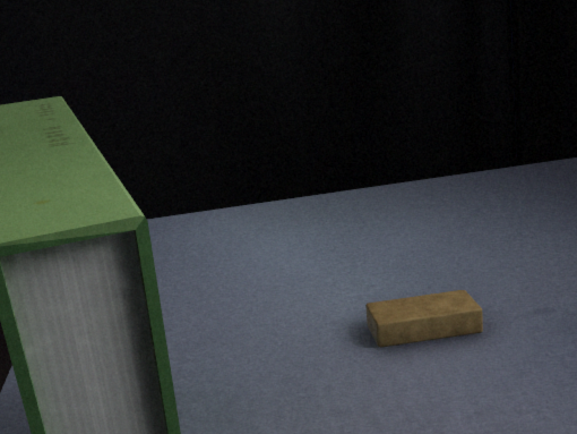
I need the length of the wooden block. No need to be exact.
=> 6 cm
